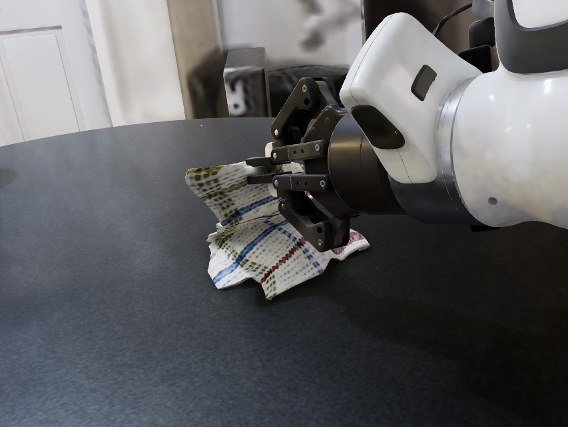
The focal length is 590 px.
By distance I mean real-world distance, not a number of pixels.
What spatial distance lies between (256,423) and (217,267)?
0.194 metres

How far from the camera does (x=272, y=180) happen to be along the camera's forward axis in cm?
47.7

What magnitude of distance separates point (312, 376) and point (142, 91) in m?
1.997

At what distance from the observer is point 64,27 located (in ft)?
7.257

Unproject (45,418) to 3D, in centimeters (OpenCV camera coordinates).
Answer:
(-15.8, 13.6, 39.5)

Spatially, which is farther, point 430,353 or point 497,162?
point 430,353

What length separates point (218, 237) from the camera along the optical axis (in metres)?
0.582

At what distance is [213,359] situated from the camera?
43.3 cm

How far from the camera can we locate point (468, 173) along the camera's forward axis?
30.2 centimetres

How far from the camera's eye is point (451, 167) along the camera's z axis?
0.307m

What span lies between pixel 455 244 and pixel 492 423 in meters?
0.228

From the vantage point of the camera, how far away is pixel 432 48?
0.323 m

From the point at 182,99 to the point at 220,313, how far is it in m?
1.827

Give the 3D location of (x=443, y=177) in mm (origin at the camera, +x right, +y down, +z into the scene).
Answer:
(86, -19, 313)

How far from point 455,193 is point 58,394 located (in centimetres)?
30.2

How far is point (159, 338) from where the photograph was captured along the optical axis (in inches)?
18.28

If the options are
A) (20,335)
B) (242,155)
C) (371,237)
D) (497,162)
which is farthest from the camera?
(242,155)

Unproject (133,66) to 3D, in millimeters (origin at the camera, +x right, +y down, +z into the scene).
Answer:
(-556, -543, 2199)

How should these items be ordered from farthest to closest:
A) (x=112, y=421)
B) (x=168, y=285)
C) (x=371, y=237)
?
(x=371, y=237) → (x=168, y=285) → (x=112, y=421)

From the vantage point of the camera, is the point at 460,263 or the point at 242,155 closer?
the point at 460,263

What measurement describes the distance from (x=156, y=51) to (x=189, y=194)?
1.559 metres

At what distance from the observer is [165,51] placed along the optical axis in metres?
2.143
